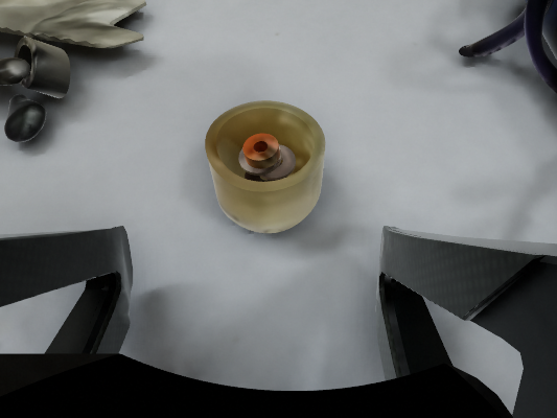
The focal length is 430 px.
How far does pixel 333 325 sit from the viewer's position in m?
0.100

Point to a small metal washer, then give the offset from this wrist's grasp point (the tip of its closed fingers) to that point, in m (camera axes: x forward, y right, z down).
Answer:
(245,168), offset (0.014, -0.002, -0.021)

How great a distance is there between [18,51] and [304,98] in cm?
9.2

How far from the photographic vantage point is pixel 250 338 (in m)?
0.100

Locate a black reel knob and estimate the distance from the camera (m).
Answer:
[23, 115], 0.131 m

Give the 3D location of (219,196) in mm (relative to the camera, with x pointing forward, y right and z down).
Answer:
(113, -15, -3)

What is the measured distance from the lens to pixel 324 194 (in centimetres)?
12.1

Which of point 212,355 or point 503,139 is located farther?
point 503,139

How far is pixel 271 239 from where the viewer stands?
0.114m

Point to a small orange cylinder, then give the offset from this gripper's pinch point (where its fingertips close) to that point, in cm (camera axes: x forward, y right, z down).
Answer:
(267, 162), offset (1.0, 0.3, -2.2)

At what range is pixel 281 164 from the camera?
11.4cm

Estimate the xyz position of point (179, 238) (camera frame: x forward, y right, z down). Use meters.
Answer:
(0.115, -0.026, 0.008)

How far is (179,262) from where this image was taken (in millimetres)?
111

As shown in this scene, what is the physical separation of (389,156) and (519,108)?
49 millimetres

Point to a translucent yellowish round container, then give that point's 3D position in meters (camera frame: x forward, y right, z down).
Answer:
[298, 189], at (0.104, 0.005, -0.005)

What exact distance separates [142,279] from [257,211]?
0.033m

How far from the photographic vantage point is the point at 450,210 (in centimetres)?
11.7

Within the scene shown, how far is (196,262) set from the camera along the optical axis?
0.111 meters

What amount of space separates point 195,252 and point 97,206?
33 millimetres
